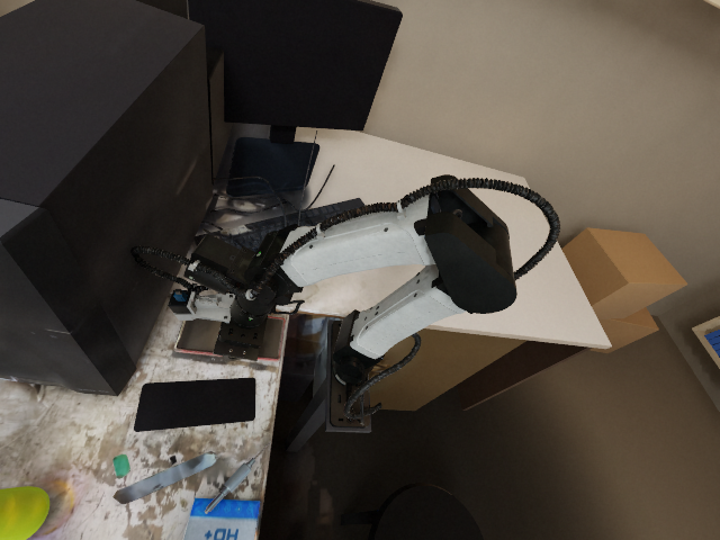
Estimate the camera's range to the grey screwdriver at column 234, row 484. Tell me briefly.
18.9 in, roughly.

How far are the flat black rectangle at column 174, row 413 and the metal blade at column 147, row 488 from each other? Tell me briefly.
Straight line: 3.9 in.

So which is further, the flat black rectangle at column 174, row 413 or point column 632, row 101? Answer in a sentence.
Point column 632, row 101 sits farther back.

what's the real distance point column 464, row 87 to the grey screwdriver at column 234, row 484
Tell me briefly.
46.8 in

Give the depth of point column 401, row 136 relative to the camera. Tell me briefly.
Depth: 47.5 in.

